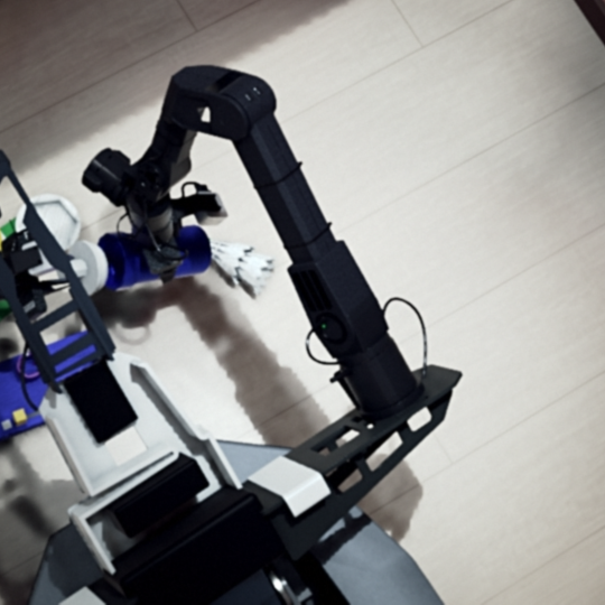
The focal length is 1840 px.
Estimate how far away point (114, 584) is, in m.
2.242
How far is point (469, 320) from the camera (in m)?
2.822
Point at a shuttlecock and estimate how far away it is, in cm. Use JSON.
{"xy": [247, 272], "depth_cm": 274.9}
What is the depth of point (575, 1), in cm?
300.2
